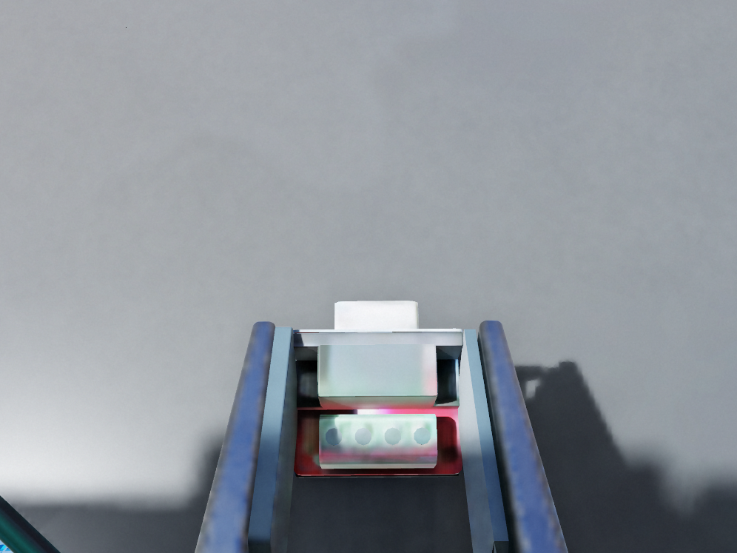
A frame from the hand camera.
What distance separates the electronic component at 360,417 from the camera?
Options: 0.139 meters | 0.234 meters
0.139 meters
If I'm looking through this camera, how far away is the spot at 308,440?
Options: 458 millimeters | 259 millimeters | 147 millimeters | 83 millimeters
147 millimeters
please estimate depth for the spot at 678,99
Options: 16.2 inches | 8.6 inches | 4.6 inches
8.6 inches
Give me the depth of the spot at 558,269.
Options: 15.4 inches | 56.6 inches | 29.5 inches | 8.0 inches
8.0 inches
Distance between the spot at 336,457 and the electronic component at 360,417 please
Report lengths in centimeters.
0.8 centimeters.
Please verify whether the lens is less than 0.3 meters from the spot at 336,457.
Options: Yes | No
Yes
